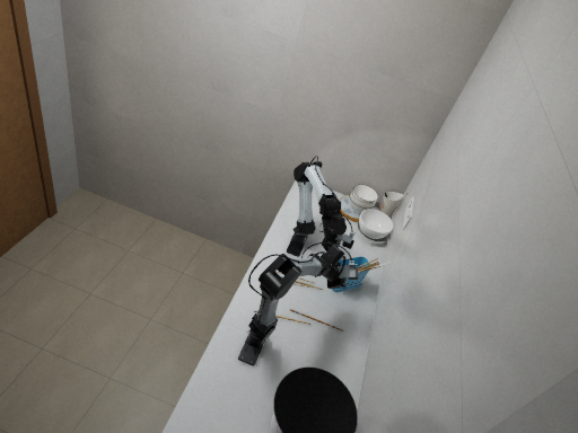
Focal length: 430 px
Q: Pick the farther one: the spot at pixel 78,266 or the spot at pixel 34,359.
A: Of the pair the spot at pixel 78,266 and the spot at pixel 34,359, the one farther out is the spot at pixel 78,266.
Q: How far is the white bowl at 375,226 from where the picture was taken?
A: The picture puts the white bowl at 375,226 at a depth of 2.36 m.
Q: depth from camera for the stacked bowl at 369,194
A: Along the camera's viewing axis, the stacked bowl at 369,194 is 2.43 m out.
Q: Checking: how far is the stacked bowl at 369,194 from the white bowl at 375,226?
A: Measured in 3D, the distance from the stacked bowl at 369,194 to the white bowl at 375,226 is 0.19 m.
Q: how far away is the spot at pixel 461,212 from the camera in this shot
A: The z-distance from the camera to the spot at pixel 461,212 is 1.32 m.
